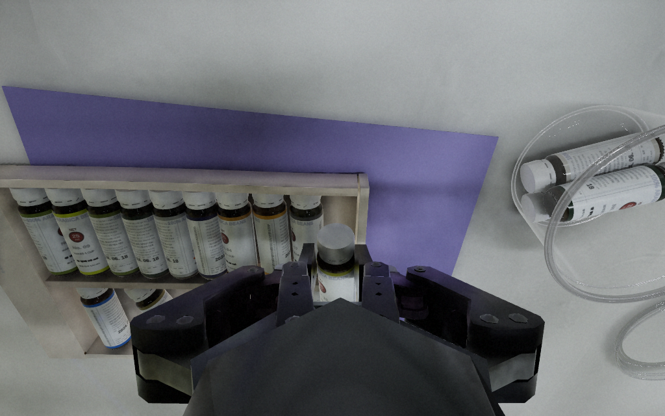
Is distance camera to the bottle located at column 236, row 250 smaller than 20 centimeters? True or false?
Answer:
false
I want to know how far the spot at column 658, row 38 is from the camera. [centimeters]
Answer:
19.9
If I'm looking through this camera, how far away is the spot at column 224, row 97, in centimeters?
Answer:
21.7
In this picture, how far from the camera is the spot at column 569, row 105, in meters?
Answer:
0.219
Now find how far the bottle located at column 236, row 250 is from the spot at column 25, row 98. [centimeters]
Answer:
16.7
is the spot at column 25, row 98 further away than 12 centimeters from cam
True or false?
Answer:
true
